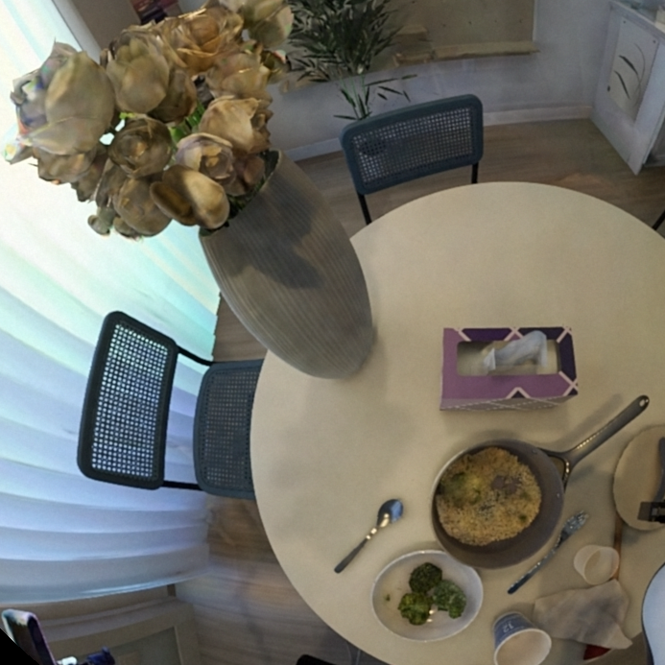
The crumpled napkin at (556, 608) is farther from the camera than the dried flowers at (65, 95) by 29.3cm.
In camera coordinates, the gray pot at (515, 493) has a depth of 49.3cm.
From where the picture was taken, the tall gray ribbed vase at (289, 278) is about 34.7cm away.
